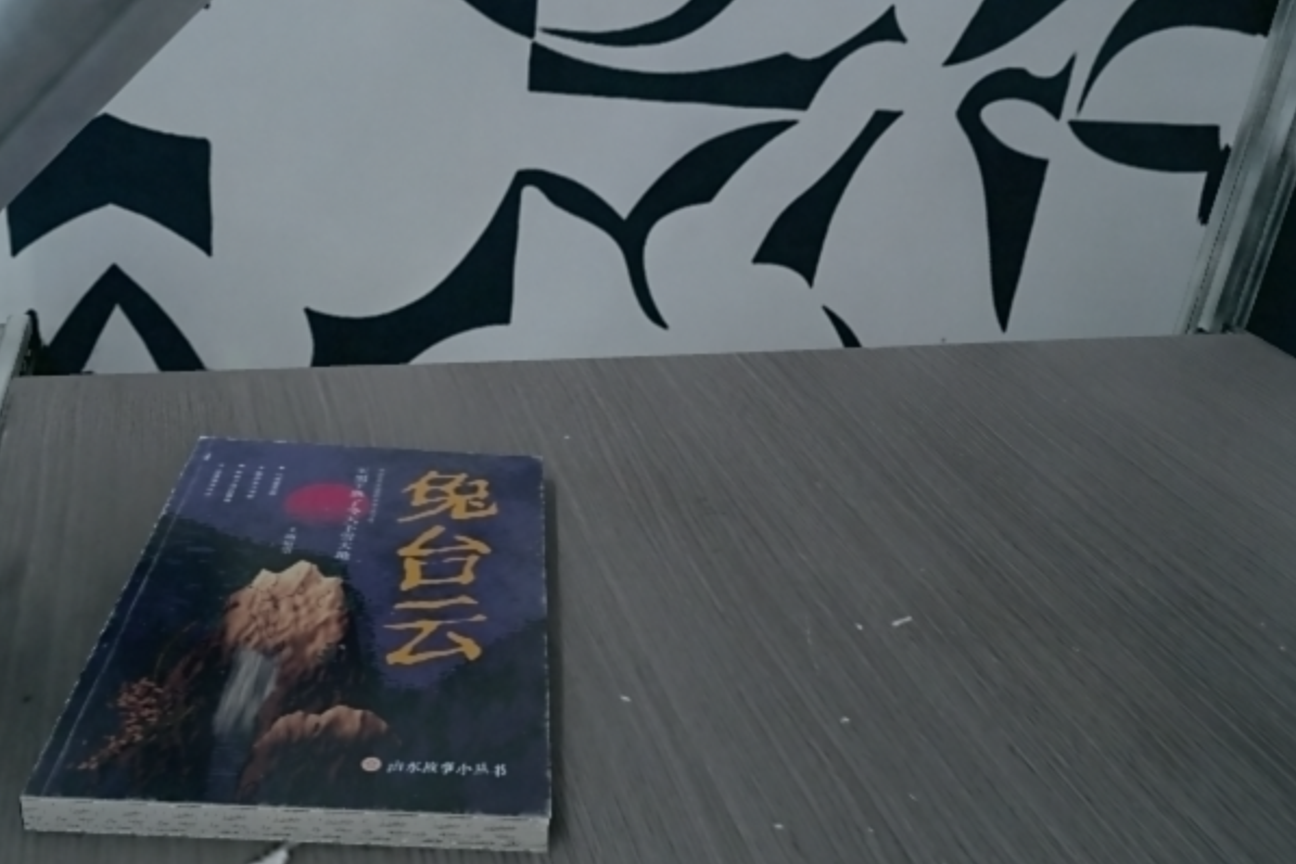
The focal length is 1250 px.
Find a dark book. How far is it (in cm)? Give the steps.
Position in the image: (402, 580)
Edge pixels: (102, 632), (546, 652)
Size in the image = sqrt((546 - 102)^2 + (652 - 632)^2) = 444 px
Actual size ≈ 14.4 cm
Distance = focal length * actual size / size in the image = 1250 * 14.4 / 444 = 40.5 cm
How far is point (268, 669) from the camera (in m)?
0.39
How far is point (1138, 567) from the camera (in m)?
0.52
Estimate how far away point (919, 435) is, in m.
0.61
